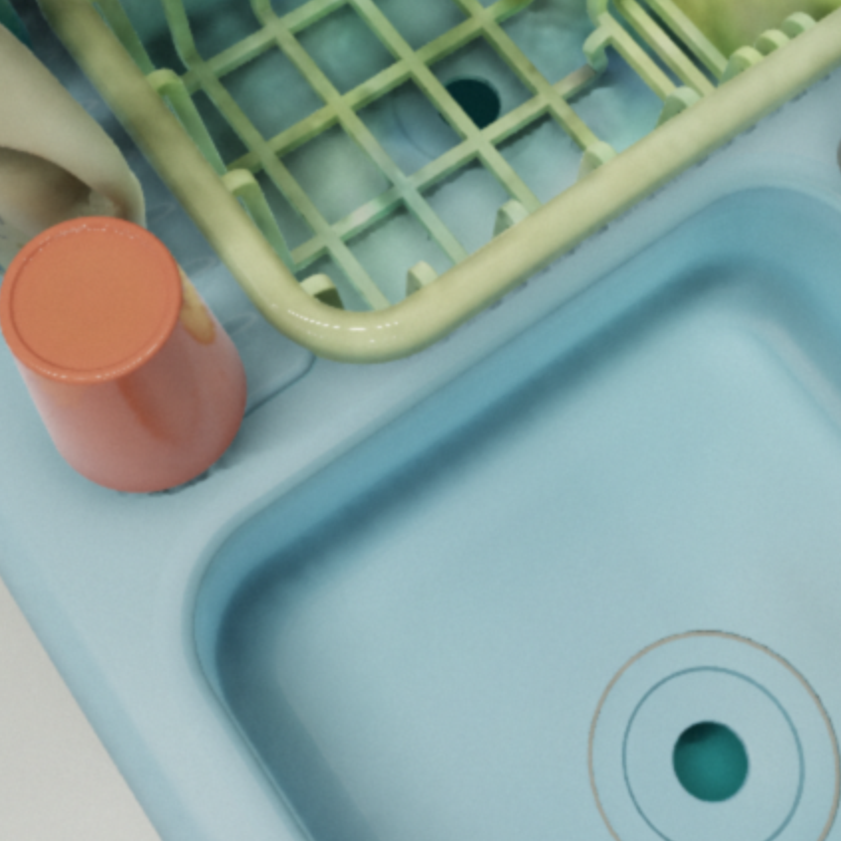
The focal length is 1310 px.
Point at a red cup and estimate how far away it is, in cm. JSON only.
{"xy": [106, 390], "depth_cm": 21.9}
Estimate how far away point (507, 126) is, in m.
0.358
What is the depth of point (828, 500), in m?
0.329
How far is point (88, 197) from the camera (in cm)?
24.9
